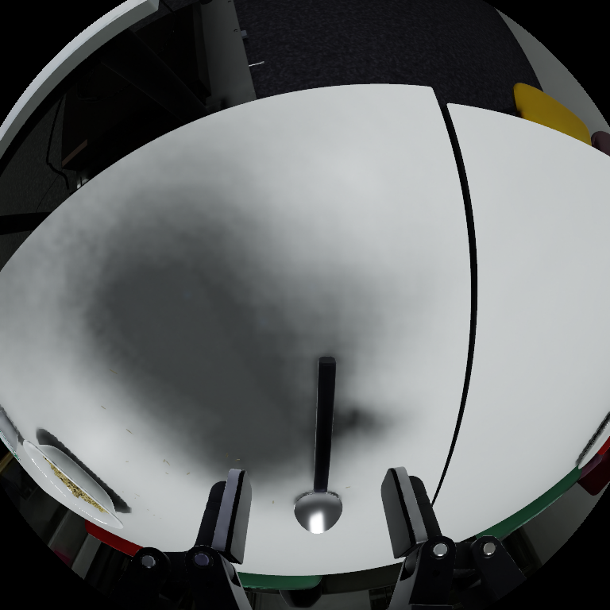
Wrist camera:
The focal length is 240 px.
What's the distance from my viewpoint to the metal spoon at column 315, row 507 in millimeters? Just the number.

168

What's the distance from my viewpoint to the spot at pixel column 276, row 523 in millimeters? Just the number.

192

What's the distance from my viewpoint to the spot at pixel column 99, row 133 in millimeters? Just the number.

346

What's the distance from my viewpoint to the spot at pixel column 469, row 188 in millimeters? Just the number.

97

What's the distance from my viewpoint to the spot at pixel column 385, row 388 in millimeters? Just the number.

131

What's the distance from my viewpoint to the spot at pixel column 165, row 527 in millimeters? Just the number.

231

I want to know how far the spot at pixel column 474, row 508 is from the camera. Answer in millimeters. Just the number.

211

